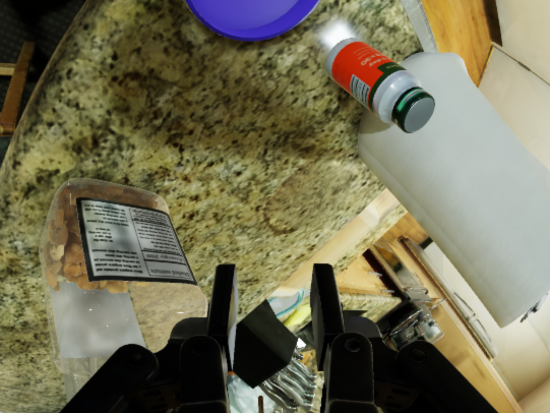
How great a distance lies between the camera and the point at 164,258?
0.853ft

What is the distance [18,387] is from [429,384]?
27.19 inches

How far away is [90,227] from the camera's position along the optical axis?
0.233m

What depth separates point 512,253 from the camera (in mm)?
269

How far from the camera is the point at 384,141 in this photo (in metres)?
0.374

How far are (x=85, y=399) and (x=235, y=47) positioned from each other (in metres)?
0.263

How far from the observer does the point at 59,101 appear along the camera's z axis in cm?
21.7

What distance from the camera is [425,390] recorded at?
0.079m

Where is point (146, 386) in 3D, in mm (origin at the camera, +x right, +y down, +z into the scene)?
(-36, 49, 83)

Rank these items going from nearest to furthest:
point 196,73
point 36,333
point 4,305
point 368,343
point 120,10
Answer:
point 368,343, point 120,10, point 196,73, point 4,305, point 36,333

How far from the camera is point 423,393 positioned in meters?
0.080

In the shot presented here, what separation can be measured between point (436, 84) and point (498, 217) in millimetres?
157

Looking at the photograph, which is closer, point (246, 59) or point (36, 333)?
point (246, 59)

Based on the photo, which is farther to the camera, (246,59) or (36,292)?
(36,292)

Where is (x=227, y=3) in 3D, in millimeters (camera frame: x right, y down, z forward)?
(-35, -152, 228)

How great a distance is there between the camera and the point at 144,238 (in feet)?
0.861

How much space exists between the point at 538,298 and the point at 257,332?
57.9 cm
